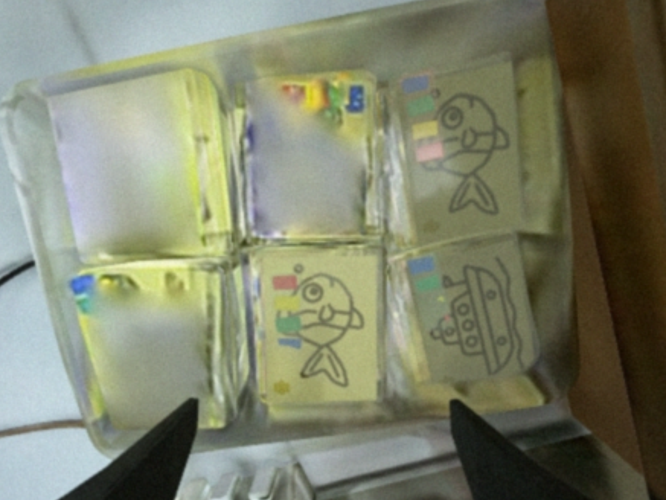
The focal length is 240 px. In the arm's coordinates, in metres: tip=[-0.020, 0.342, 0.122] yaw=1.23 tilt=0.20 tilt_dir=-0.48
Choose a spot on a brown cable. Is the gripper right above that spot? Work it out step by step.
Brown cable: pixel (81, 426)
Where the gripper would land: (326, 313)
Gap right in the picture ≈ -0.258 m
Gap up in the picture ≈ -0.152 m
Picture right, in the arm's axes = (cos(yaw), sin(yaw)) = (cos(1.23), sin(1.23)) = (0.334, 0.942)
Picture up, in the arm's axes = (-sin(yaw), cos(yaw)) = (-0.942, 0.334)
Move = gap right × picture right + gap up × picture up = -0.258 × (0.334, 0.942) + (-0.152) × (-0.942, 0.334) = (0.057, -0.294) m
Target = tip + move = (-0.020, 0.342) + (0.057, -0.294) = (0.037, 0.048) m
Length of the move = √(0.057² + (-0.294)²) = 0.299 m
Lined up (within 0.02 m)? 0.299 ≥ 0.02, so no
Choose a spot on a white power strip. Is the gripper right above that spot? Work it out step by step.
White power strip: pixel (287, 493)
Where the gripper would land: (326, 313)
Gap right in the picture ≈ -0.037 m
Gap up in the picture ≈ -0.196 m
Picture right, in the arm's axes = (cos(yaw), sin(yaw)) = (cos(1.23), sin(1.23)) = (0.334, 0.942)
Picture up, in the arm's axes = (-sin(yaw), cos(yaw)) = (-0.942, 0.334)
Move = gap right × picture right + gap up × picture up = -0.037 × (0.334, 0.942) + (-0.196) × (-0.942, 0.334) = (0.172, -0.100) m
Target = tip + move = (-0.020, 0.342) + (0.172, -0.100) = (0.152, 0.242) m
Length of the move = √(0.172² + (-0.100)²) = 0.199 m
Lined up (within 0.02 m)? 0.199 ≥ 0.02, so no
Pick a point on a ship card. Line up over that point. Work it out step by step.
Ship card: pixel (485, 294)
Where the gripper would land: (326, 313)
Gap right in the picture ≈ 0.121 m
Gap up in the picture ≈ 0.012 m
Picture right, in the arm's axes = (cos(yaw), sin(yaw)) = (cos(1.23), sin(1.23)) = (0.334, 0.942)
Picture up, in the arm's axes = (-sin(yaw), cos(yaw)) = (-0.942, 0.334)
Move = gap right × picture right + gap up × picture up = 0.121 × (0.334, 0.942) + 0.012 × (-0.942, 0.334) = (0.029, 0.118) m
Target = tip + move = (-0.020, 0.342) + (0.029, 0.118) = (0.009, 0.460) m
Length of the move = √(0.029² + 0.118²) = 0.122 m
Lined up already (within 0.02 m)? 0.122 ≥ 0.02, so no
